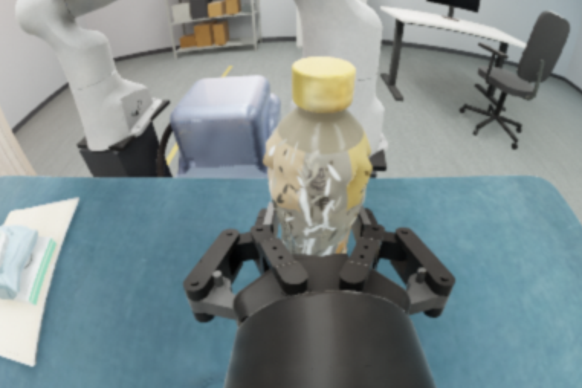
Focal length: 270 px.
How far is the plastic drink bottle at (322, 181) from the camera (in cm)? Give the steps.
Physical span: about 5.5 cm
Opposite edges: (268, 178), (366, 184)
Span in the image = sqrt((366 - 268)^2 + (184 - 178)^2) = 98 px
Distance = focal length * physical span / span in the image = 270 * 5.5 / 98 = 15.2 cm
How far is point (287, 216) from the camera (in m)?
0.162
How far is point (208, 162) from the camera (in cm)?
59.7
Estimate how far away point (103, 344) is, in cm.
19.9
